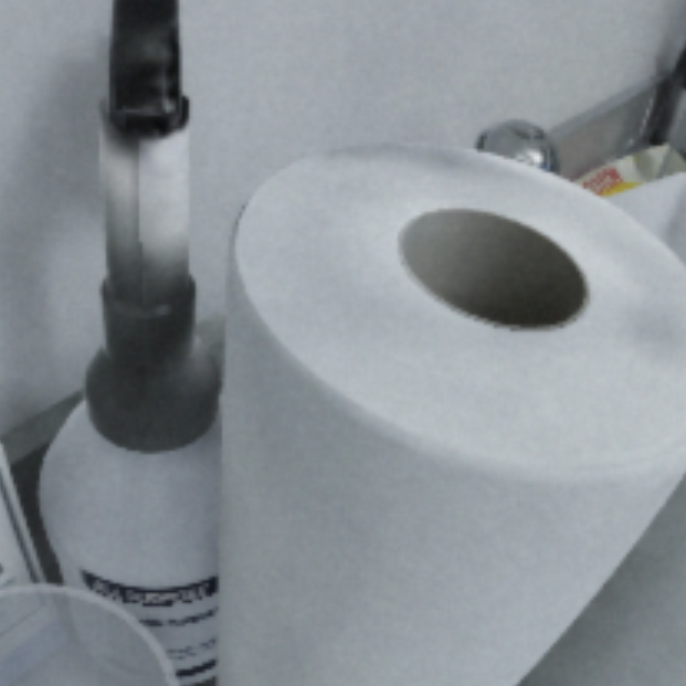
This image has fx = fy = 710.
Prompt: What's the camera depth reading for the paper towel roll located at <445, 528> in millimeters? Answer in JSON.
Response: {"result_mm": 113}

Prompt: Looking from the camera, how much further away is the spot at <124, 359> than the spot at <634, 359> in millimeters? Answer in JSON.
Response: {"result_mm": 93}

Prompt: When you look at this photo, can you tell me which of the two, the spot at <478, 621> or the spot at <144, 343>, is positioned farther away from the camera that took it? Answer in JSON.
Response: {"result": "spot at <144, 343>"}

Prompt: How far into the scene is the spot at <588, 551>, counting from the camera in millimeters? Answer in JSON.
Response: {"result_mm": 120}

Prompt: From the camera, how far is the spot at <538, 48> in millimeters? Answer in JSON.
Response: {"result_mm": 578}

